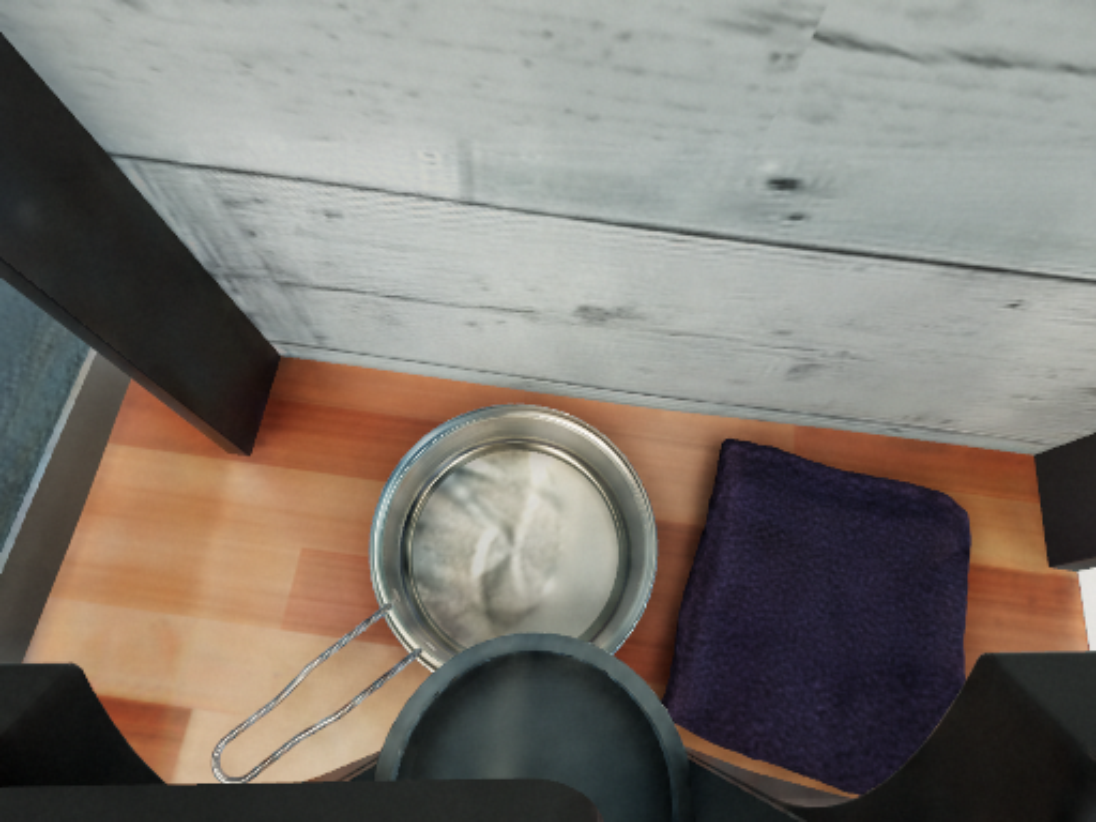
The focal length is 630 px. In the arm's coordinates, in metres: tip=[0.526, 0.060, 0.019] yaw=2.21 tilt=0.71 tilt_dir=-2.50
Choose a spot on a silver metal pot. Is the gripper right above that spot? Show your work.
Silver metal pot: pixel (544, 536)
Going straight down, the gripper lands at: (527, 743)
Offset right in the picture: about 0.006 m
Offset up in the picture: about 0.064 m
Picture right, in the arm's axes = (cos(yaw), sin(yaw)) = (cos(2.21), sin(2.21)) = (-0.597, 0.803)
Picture up, in the arm's axes = (-sin(yaw), cos(yaw)) = (-0.803, -0.597)
Move = offset right * picture right + offset up * picture up = 0.006 * (-0.597, 0.803) + 0.064 * (-0.803, -0.597) = (-0.055, -0.033) m
New position = tip + move = (0.526, 0.060) + (-0.055, -0.033) = (0.471, 0.027) m
Length of the move = sqrt((-0.055)^2 + (-0.033)^2) = 0.064 m
Lined up (within 0.02 m)? 0.064 >= 0.02, so no
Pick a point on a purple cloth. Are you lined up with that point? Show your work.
Purple cloth: pixel (818, 675)
Going straight down, the gripper lands at: (527, 743)
Offset right in the picture: about 0.103 m
Offset up in the picture: about 0.014 m
Picture right, in the arm's axes = (cos(yaw), sin(yaw)) = (cos(2.21), sin(2.21)) = (-0.597, 0.803)
Picture up, in the arm's axes = (-sin(yaw), cos(yaw)) = (-0.803, -0.597)
Move = offset right * picture right + offset up * picture up = 0.103 * (-0.597, 0.803) + 0.014 * (-0.803, -0.597) = (-0.073, 0.074) m
New position = tip + move = (0.526, 0.060) + (-0.073, 0.074) = (0.453, 0.134) m
Length of the move = sqrt((-0.073)^2 + 0.074^2) = 0.104 m
Lined up (within 0.02 m)? 0.104 >= 0.02, so no
